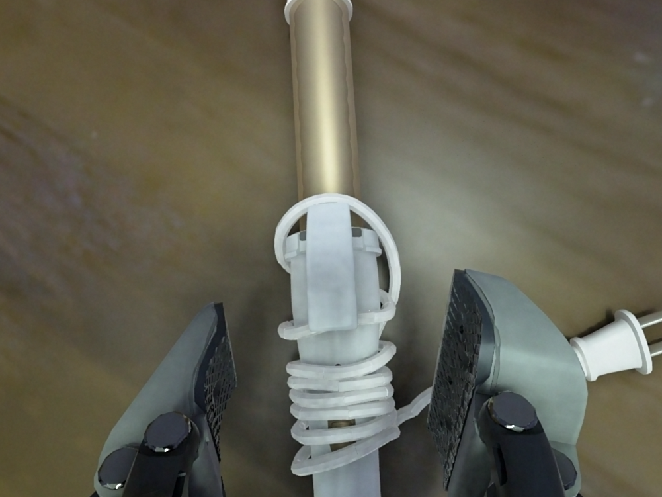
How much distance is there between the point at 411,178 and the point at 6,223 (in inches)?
7.31

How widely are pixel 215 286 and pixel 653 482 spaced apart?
0.652ft

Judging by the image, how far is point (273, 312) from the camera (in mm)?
189

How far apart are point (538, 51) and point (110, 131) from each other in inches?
7.82

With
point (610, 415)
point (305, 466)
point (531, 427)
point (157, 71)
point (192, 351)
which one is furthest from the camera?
point (157, 71)

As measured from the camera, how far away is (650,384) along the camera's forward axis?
17.8cm

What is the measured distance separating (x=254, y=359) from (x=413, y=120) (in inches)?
5.00

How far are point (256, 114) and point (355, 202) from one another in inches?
2.99

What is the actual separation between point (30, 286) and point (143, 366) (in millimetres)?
64

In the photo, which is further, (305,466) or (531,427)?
(305,466)

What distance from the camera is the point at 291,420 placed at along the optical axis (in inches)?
7.24

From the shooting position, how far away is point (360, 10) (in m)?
0.20

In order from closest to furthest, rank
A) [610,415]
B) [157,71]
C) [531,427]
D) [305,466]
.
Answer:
1. [531,427]
2. [305,466]
3. [610,415]
4. [157,71]

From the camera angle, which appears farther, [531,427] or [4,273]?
[4,273]

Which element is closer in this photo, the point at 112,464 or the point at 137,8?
the point at 112,464

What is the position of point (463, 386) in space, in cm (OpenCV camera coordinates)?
(3.1, 3.2, 10.0)

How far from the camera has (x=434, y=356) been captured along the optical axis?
0.18m

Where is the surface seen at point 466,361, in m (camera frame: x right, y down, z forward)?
(0.031, 0.026, 0.099)

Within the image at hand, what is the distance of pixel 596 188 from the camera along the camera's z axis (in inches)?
7.36

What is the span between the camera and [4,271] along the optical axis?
0.646 feet

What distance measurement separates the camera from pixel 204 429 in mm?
84

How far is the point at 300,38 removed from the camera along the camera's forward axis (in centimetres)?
17.0

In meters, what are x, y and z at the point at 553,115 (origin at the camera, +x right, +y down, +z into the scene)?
(0.099, -0.059, 0.191)
